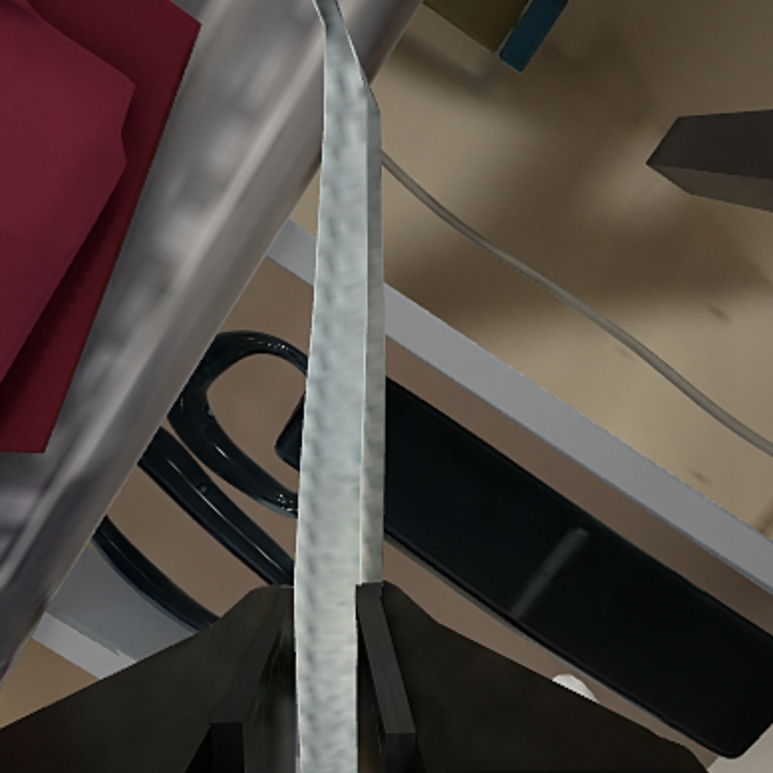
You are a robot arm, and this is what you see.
1. Estimate how far the long black case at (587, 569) sits to the left or right of the gripper tips. Report lengths in cm. A rough figure will do. Number only. Use signs: + is right.
+6
2. how far in front of the tool tip is the long black case, along the approach
Report lengths in cm. A rough figure will do. Number only.
13
